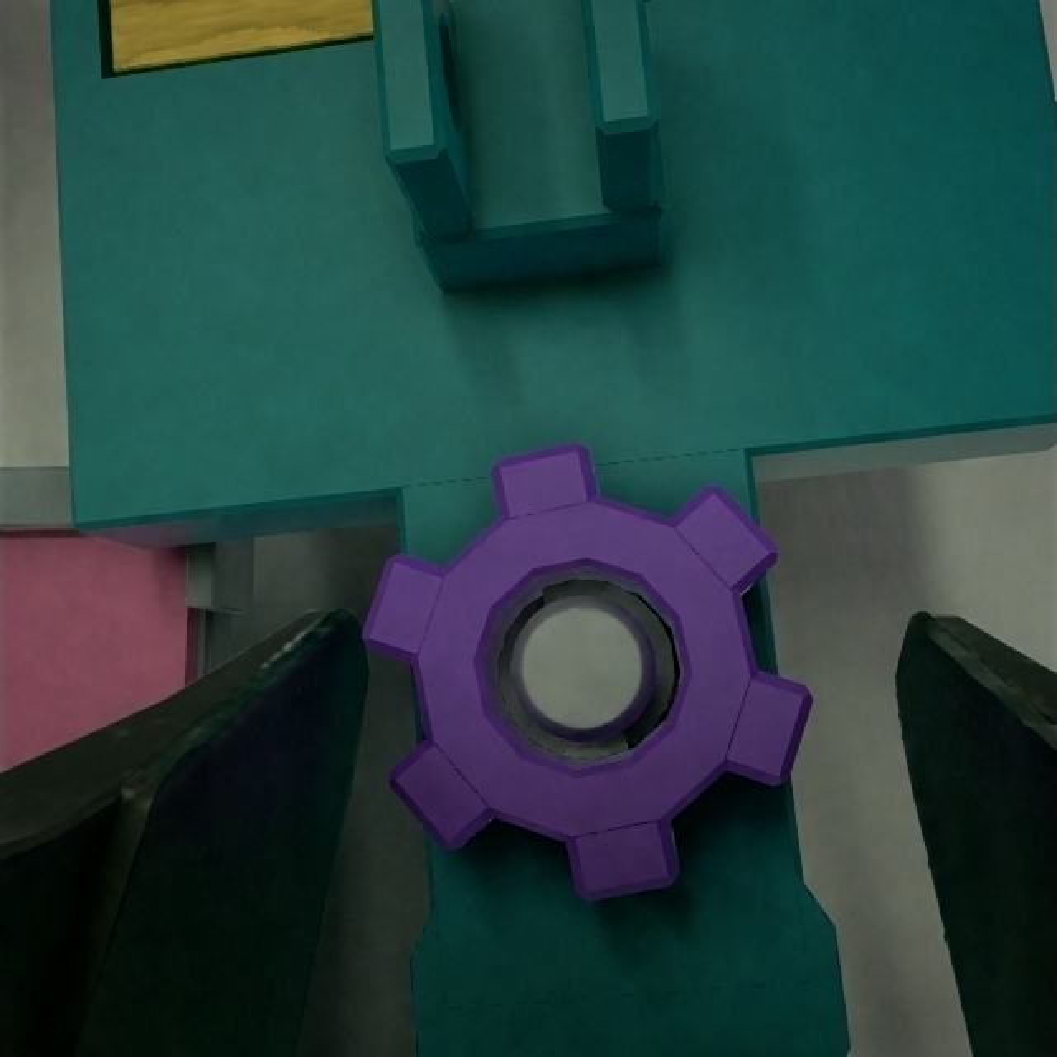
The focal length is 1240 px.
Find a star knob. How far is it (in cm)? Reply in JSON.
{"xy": [691, 597], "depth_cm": 13.0}
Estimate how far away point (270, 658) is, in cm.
12.6
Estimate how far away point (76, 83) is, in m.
0.172
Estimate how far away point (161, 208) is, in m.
0.168
